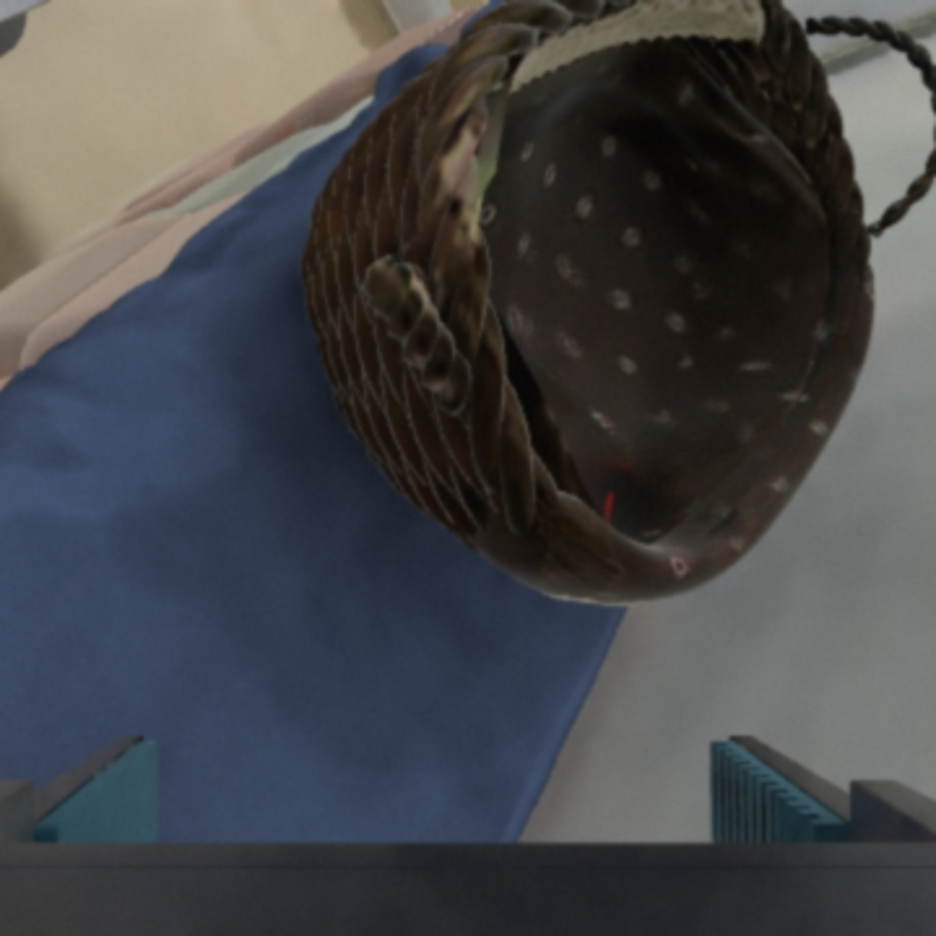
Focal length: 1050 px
Tell me how far the end effector's fingertips are from the spot at [846, 261]. Write numbers in words.
Answer: forty centimetres
Tell me how far the end effector's fingertips are from the spot at [336, 812]. Write numbers in words.
Answer: nineteen centimetres
Tell me how far the end effector's fingertips are from the spot at [487, 750]. Write numbers in words.
Answer: twenty-four centimetres
